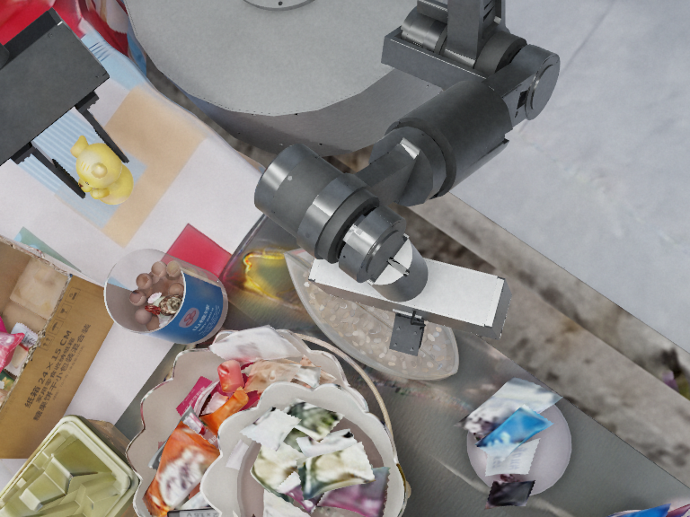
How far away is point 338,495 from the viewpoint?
3.414ft

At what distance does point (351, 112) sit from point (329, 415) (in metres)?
0.647

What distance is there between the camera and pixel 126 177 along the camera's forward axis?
1285 millimetres

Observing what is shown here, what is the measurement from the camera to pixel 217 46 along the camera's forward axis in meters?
1.603

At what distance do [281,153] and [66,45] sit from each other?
449 mm

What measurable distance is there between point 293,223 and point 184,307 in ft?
1.626

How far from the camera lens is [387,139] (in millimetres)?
865

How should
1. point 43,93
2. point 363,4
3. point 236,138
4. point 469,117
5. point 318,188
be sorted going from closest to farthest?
point 318,188, point 469,117, point 43,93, point 363,4, point 236,138

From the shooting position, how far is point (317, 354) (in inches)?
48.76

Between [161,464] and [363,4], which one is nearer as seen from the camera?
[161,464]

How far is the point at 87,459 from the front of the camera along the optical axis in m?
1.261

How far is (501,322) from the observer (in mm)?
970

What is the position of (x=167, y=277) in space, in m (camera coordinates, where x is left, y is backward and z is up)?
(0.216, -1.343, -0.024)

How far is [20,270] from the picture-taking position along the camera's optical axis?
143.8cm

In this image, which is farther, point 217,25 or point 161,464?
point 217,25

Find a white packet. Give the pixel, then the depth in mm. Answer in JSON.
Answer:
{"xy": [234, 346], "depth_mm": 1258}

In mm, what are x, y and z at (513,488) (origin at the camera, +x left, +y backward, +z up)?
(-184, -1201, -251)

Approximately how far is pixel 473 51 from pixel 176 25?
73.8 centimetres
